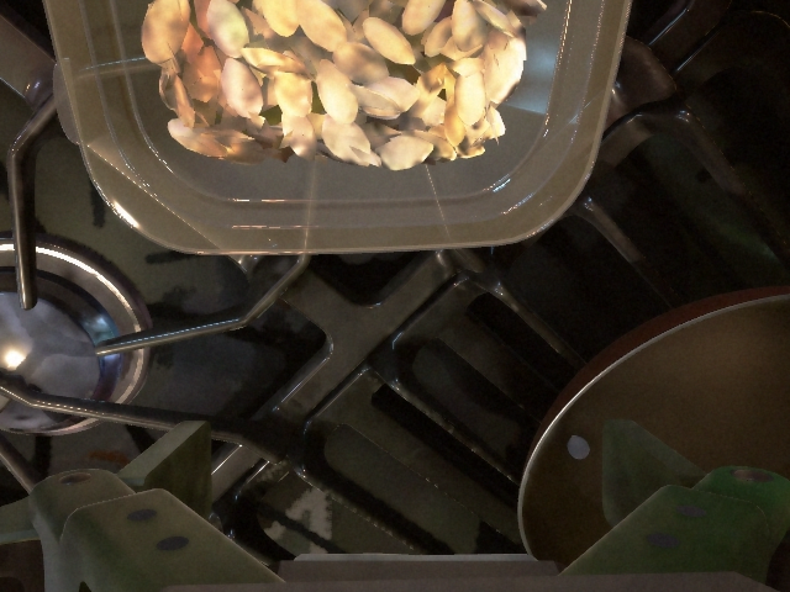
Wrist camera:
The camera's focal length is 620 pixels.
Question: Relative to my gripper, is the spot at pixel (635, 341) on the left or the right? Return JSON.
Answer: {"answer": "right"}

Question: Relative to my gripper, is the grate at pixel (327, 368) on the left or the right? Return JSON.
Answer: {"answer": "left"}

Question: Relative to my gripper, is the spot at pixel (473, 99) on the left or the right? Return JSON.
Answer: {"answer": "right"}

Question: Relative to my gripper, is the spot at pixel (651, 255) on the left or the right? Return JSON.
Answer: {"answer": "right"}

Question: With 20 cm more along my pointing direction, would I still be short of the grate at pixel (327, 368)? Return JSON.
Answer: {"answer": false}

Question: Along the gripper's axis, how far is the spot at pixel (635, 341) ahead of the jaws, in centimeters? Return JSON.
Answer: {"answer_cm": 9.0}

